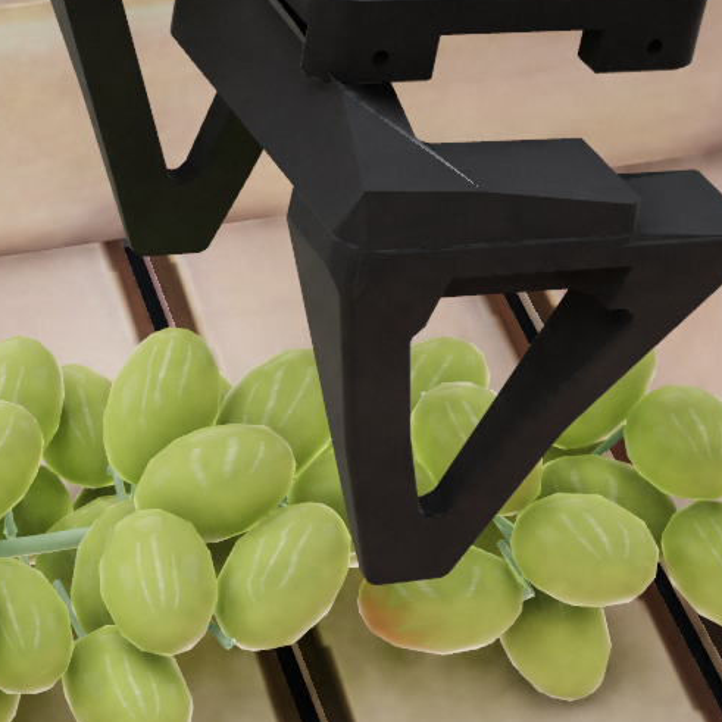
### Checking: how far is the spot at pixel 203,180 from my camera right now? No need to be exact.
23 inches

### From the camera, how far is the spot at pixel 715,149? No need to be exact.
28 inches

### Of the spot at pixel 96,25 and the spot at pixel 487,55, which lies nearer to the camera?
the spot at pixel 96,25

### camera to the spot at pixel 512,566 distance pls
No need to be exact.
22 inches

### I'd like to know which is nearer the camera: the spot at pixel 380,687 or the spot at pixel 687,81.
the spot at pixel 380,687

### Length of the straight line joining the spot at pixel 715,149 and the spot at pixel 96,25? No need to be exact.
8 inches

